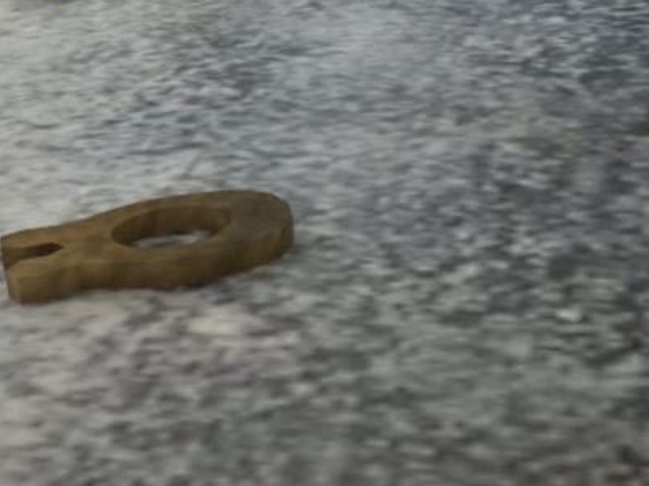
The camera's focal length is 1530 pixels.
What's the z-distance of the surface at column 184, row 267 from the camera?
A: 25.9 cm
B: 11.9 cm
A
dist the surface at column 41, row 249 to the surface at column 96, row 229? Use cm.
1.0 cm
Work out how far the surface at column 41, row 249 is from the camera's viewpoint.
A: 16.2 cm
B: 26.7 cm
B
Please estimate how far the surface at column 184, row 267 lies from the surface at column 233, row 236. Use cm.
1.1 cm
distance camera the surface at column 265, row 195
A: 27.9 cm
B: 109.1 cm
C: 55.1 cm
A
From where this photo was taken, how far away is the surface at column 233, row 236?
A: 8.5 cm
B: 15.0 cm
C: 26.4 cm
C
